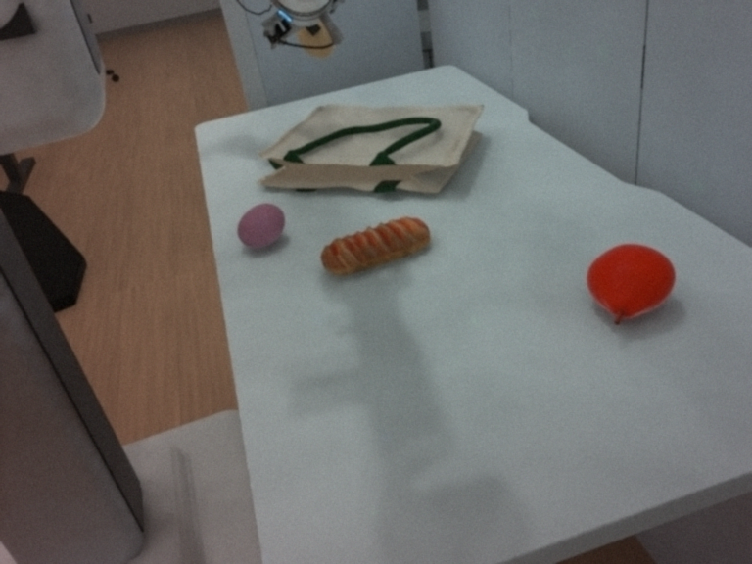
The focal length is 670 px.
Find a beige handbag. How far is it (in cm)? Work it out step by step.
Position in the image: (363, 133)
Endpoints: (264, 148), (472, 148)
Apparent size = 472 − 264 = 208 px
True size ≈ 34.3 cm
Distance = focal length × true size / apparent size = 670 × 34.3 / 208 = 110.5 cm
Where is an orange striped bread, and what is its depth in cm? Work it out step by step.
Position in the image: (352, 250)
Endpoints: (322, 264), (428, 227)
Apparent size = √((428 − 322)² + (264 − 227)²) = 112 px
True size ≈ 14.6 cm
Distance = focal length × true size / apparent size = 670 × 14.6 / 112 = 87.3 cm
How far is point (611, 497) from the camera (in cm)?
51.8
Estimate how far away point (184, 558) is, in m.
1.000
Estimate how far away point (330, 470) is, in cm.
58.4
